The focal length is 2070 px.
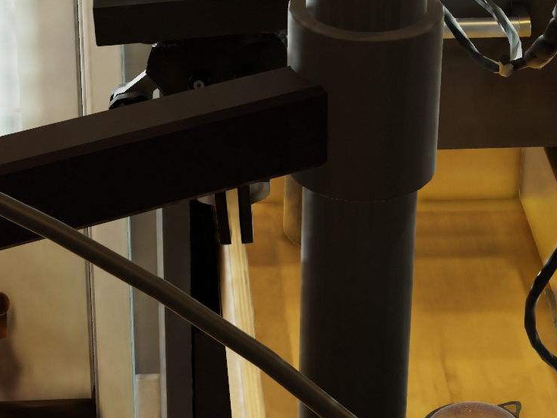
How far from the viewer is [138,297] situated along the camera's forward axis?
233.9 centimetres

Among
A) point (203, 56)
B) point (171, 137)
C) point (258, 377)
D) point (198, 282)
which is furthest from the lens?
point (198, 282)

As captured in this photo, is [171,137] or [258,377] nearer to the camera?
[171,137]

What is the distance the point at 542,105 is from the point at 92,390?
1.10 meters

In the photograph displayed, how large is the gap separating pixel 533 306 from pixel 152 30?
272 millimetres

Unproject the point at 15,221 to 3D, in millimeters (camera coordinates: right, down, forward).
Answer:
(-58, 3, 460)

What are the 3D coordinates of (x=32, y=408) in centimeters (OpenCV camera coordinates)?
(-29.5, 23.9, 248.1)

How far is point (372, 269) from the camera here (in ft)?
1.96

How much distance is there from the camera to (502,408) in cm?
145.9

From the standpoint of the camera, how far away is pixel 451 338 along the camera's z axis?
154.1 centimetres

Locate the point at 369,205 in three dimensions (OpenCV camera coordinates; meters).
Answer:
(0.026, -0.001, 0.588)

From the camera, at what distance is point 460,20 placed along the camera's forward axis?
146.7 cm

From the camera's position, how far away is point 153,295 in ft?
1.47

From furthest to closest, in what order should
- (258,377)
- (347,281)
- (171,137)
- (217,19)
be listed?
(258,377)
(217,19)
(347,281)
(171,137)

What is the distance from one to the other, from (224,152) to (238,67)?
0.58 m

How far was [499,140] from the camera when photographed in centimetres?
155.3

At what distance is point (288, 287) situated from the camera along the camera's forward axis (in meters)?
1.60

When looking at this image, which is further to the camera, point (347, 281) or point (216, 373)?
point (216, 373)

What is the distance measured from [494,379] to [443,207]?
0.811ft

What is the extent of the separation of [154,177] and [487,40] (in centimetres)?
97.9

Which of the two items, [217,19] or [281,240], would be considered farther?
[281,240]

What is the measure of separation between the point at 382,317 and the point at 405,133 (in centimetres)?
6.2

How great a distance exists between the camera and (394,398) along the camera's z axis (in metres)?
0.63
